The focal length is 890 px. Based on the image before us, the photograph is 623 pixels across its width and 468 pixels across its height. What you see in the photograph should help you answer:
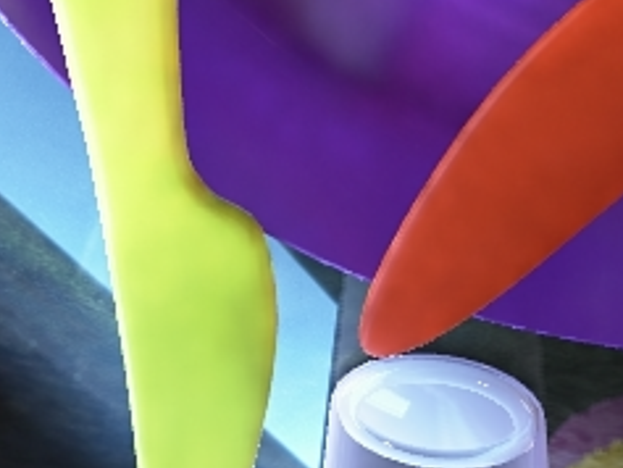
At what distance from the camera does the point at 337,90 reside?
125 millimetres

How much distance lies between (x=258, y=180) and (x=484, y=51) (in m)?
0.034

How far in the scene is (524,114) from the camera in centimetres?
10.2

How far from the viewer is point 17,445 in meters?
0.246

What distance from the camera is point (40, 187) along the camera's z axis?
6.19 inches

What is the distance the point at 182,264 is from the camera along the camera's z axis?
0.117m

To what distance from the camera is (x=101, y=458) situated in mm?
244

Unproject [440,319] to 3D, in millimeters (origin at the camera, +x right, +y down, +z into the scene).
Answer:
(17, 11, 127)

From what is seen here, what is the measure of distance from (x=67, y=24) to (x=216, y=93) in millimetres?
27

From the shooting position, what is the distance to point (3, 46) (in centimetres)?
13.1

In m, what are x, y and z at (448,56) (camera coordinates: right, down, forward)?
(0.018, -0.024, 0.120)

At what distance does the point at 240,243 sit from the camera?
11.7 cm

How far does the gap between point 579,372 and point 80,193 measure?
0.328 feet

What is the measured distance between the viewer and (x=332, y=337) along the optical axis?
18.3 cm

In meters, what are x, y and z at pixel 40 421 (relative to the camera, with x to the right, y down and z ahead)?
(-0.071, 0.049, 0.232)
